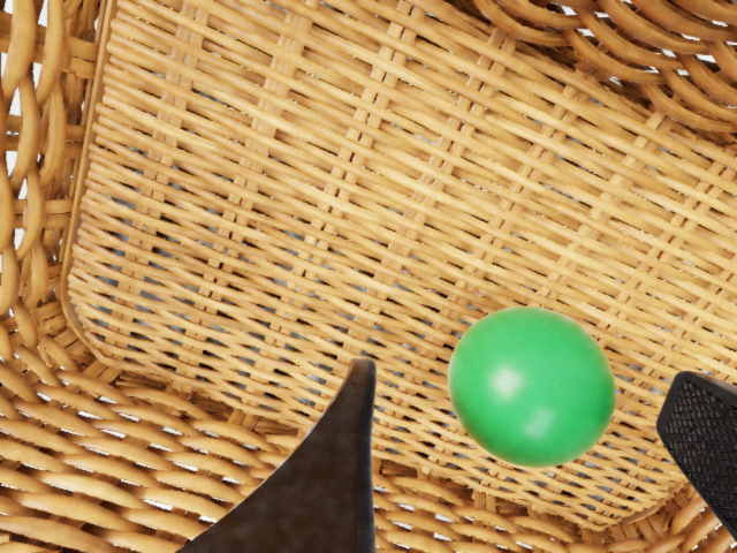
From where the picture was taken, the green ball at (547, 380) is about 0.10 m away.
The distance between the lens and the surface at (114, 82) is 0.11 m.
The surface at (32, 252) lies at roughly 0.12 m from the camera.
